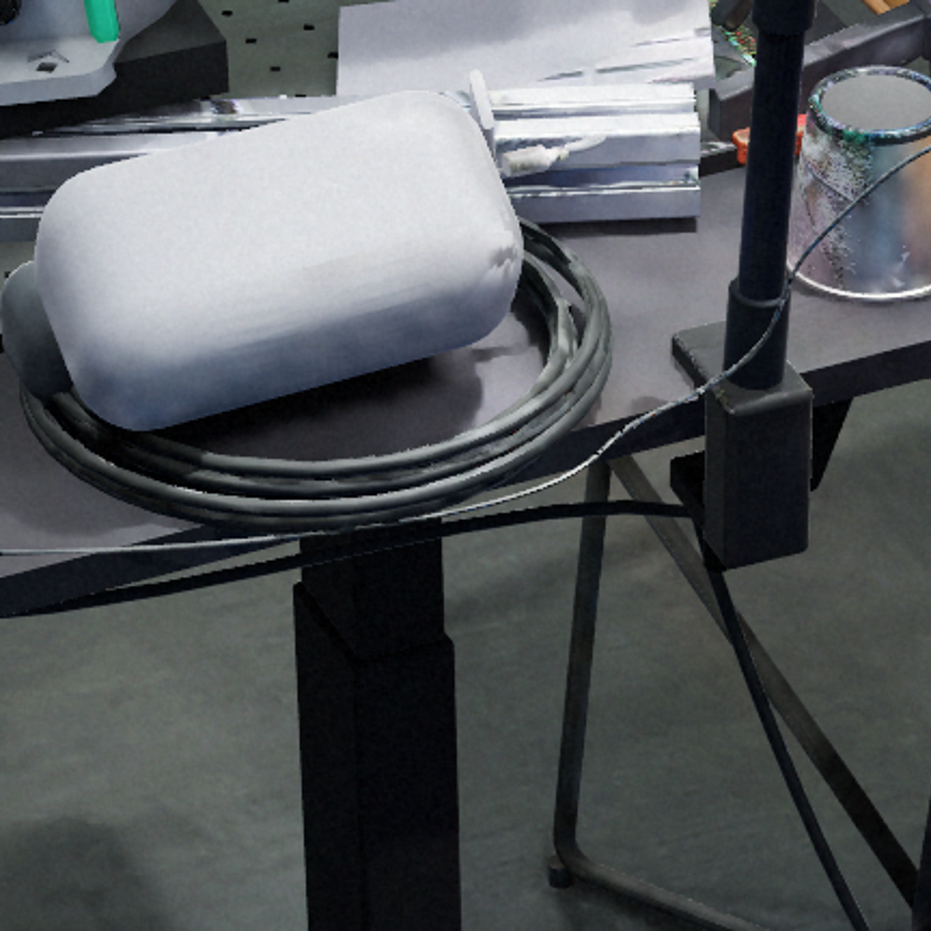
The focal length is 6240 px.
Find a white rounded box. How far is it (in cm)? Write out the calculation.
Position in the image: (320, 298)
Opposite edges: (273, 123), (340, 380)
Size in the image = sqrt((340 - 273)^2 + (380 - 123)^2) = 266 px
Actual size ≈ 9.7 cm
Depth = focal length * actual size / size in the image = 6240 * 9.7 / 266 = 227.5 cm
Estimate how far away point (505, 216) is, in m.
2.278
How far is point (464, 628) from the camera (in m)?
3.543
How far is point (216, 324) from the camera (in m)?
2.227
